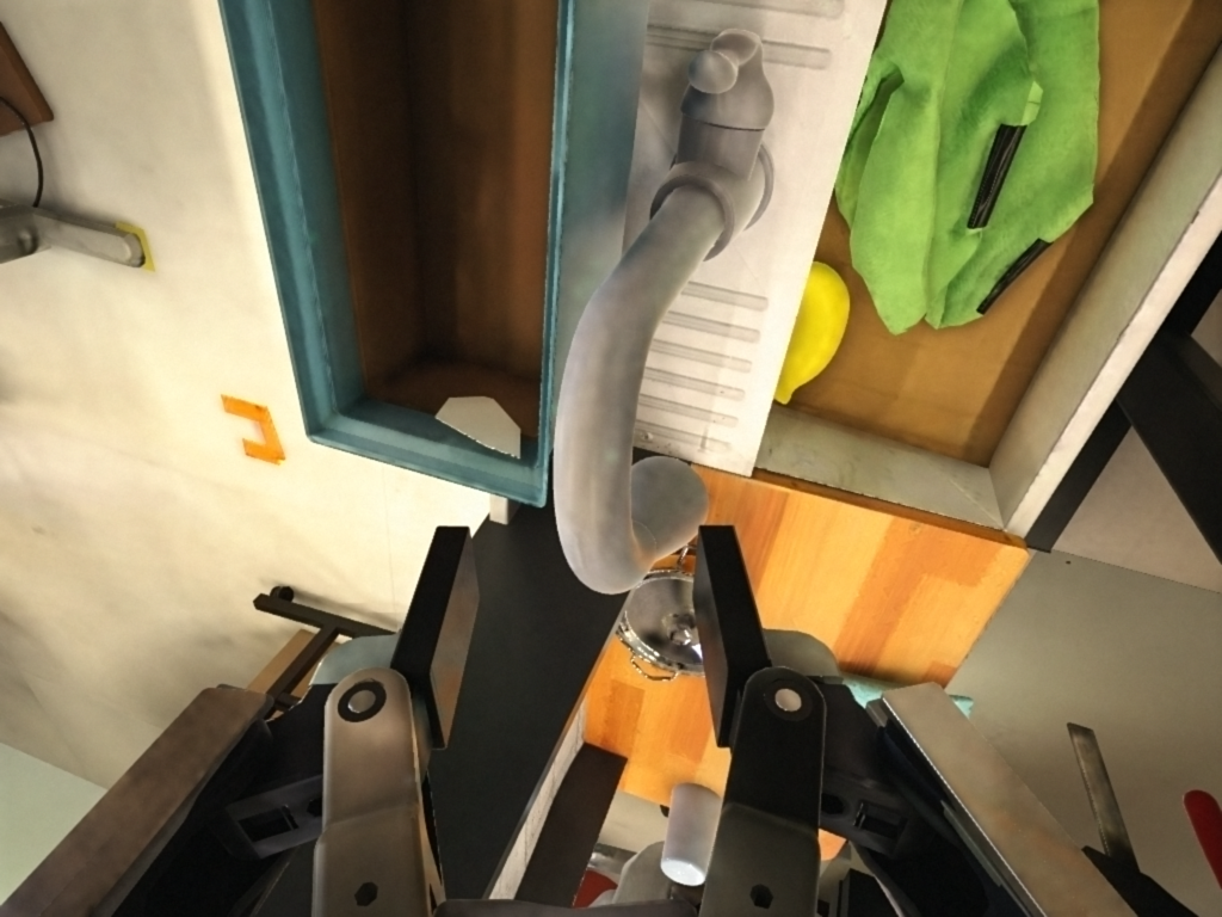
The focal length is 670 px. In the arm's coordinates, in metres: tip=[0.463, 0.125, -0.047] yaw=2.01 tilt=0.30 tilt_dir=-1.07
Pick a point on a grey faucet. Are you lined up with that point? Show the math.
Grey faucet: at (590, 462)
Where the gripper would land: (618, 491)
Error right in the picture ≈ -0.006 m
Error up in the picture ≈ 0.008 m
Picture right, in the arm's axes = (cos(yaw), sin(yaw)) = (cos(2.01), sin(2.01)) = (-0.425, 0.905)
Picture up, in the arm's axes = (-sin(yaw), cos(yaw)) = (-0.905, -0.425)
Move = error right × picture right + error up × picture up = -0.006 × (-0.425, 0.905) + 0.008 × (-0.905, -0.425) = (-0.005, -0.009) m
Goal = tip + move = (0.463, 0.125) + (-0.005, -0.009) = (0.458, 0.116) m
Distance to move = √((-0.005)² + (-0.009)²) = 0.010 m
Lined up (within 0.02 m)? 0.010 < 0.02, so yes
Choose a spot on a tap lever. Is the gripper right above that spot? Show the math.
Tap lever: at (730, 79)
Where the gripper would land: (618, 491)
Error right in the picture ≈ 0.002 m
Error up in the picture ≈ 0.080 m
Picture right, in the arm's axes = (cos(yaw), sin(yaw)) = (cos(2.01), sin(2.01)) = (-0.425, 0.905)
Picture up, in the arm's axes = (-sin(yaw), cos(yaw)) = (-0.905, -0.425)
Move = error right × picture right + error up × picture up = 0.002 × (-0.425, 0.905) + 0.080 × (-0.905, -0.425) = (-0.073, -0.032) m
Goal = tip + move = (0.463, 0.125) + (-0.073, -0.032) = (0.390, 0.093) m
Distance to move = √((-0.073)² + (-0.032)²) = 0.080 m
Lined up (within 0.02 m)? 0.080 ≥ 0.02, so no
